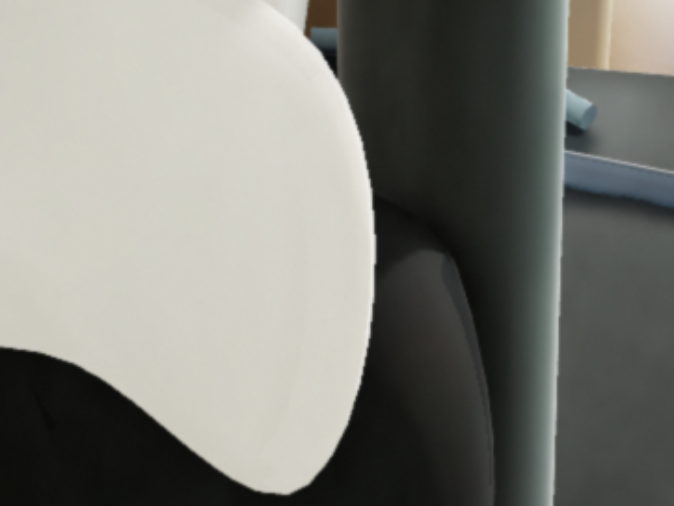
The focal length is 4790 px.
From the camera, how far is the spot at pixel (539, 365)? Round it. Tell me briefly.
=> Somewhere near 0.61 m.
From the camera, how far is the spot at pixel (524, 263)? Round it. Tell me briefly.
=> Somewhere near 0.60 m.
From the camera, how far is the spot at pixel (628, 346)? Round it. Tell me briefly.
=> Somewhere near 1.29 m.
